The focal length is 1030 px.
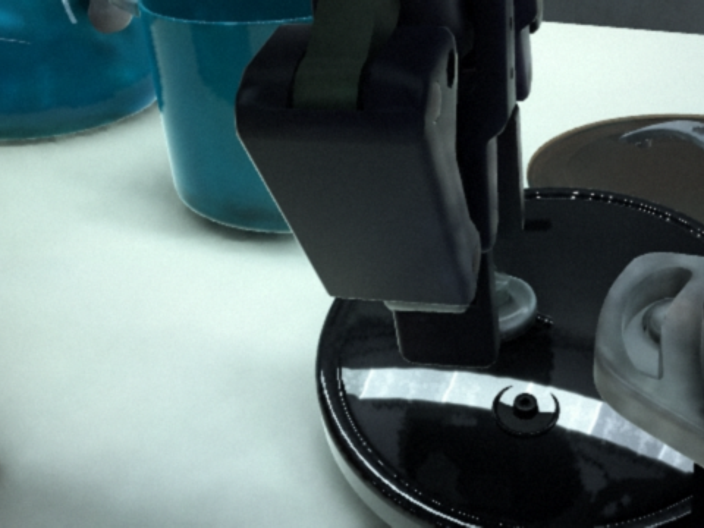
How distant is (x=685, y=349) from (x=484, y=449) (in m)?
0.075

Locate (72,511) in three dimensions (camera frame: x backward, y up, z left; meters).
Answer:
(-0.260, -0.062, 0.070)

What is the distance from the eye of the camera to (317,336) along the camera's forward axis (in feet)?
1.065

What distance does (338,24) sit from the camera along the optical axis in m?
0.144

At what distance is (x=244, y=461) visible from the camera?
27.3 centimetres

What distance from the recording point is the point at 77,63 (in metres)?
0.488

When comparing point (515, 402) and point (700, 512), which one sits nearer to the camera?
point (700, 512)

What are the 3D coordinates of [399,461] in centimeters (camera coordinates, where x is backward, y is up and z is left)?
(-24.1, -4.6, -1.1)

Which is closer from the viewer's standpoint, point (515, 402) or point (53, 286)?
point (515, 402)

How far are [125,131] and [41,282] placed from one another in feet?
0.487

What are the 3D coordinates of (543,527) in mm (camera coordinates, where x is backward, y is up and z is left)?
(-223, -58, -42)

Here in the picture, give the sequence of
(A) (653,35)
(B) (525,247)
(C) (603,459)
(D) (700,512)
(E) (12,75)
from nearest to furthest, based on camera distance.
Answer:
(D) (700,512), (C) (603,459), (B) (525,247), (E) (12,75), (A) (653,35)

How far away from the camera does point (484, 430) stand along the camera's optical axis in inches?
9.45

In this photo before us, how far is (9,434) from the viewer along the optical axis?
29.0cm

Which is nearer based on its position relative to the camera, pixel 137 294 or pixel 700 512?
pixel 700 512

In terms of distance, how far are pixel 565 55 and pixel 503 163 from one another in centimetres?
34.4

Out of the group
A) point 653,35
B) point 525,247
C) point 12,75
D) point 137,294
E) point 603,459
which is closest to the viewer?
point 603,459

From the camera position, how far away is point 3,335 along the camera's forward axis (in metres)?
0.338

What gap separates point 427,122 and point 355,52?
0.049 ft

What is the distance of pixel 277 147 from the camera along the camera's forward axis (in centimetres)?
14.3

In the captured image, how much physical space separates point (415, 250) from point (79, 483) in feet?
0.480

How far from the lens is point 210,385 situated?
30.5 cm
